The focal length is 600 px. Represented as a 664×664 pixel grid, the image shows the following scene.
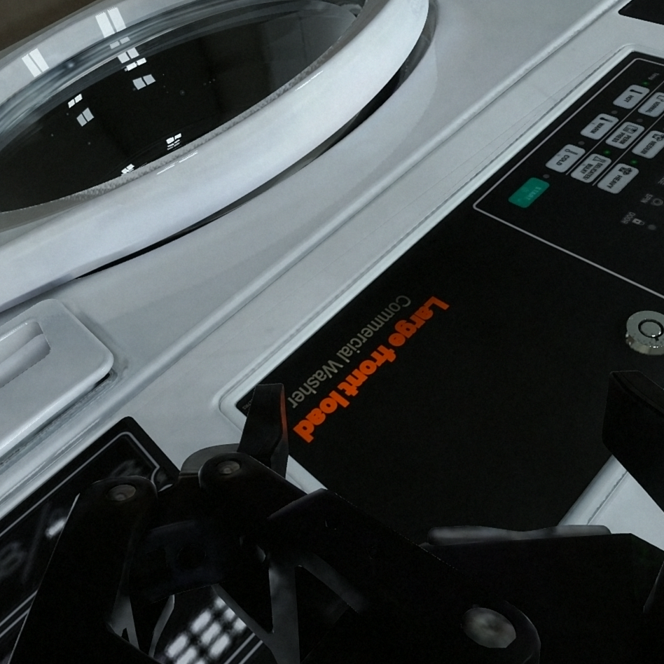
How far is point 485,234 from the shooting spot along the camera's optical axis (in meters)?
0.31

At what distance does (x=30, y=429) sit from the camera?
0.28m

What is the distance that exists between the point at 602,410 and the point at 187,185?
260 mm

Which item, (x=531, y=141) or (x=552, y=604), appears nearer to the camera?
(x=552, y=604)

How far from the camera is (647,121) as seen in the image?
1.113ft

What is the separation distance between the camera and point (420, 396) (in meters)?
0.26

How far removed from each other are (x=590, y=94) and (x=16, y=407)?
1.189 feet

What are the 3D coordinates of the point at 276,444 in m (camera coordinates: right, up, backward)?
(-0.012, -0.023, -0.126)

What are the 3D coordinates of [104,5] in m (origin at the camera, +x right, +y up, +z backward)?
(-0.258, 0.370, -0.680)

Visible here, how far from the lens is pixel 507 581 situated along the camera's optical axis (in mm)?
88

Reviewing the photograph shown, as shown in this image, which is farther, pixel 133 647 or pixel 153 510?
pixel 153 510

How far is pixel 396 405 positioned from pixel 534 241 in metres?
0.12

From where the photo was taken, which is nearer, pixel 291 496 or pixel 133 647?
pixel 133 647

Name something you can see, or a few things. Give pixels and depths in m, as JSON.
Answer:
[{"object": "heavy button", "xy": [627, 173], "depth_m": 0.317}, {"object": "medium button", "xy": [658, 140], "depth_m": 0.328}, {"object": "warm button", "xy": [596, 125], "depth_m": 0.344}, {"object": "cold button", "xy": [564, 153], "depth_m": 0.334}, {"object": "start button", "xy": [521, 199], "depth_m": 0.318}, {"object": "perm press button", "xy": [633, 129], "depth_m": 0.337}]

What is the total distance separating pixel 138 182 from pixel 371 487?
22.9 centimetres

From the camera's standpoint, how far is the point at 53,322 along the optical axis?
1.082 feet

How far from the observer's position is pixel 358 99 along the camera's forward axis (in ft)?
1.34

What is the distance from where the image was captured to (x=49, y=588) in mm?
86
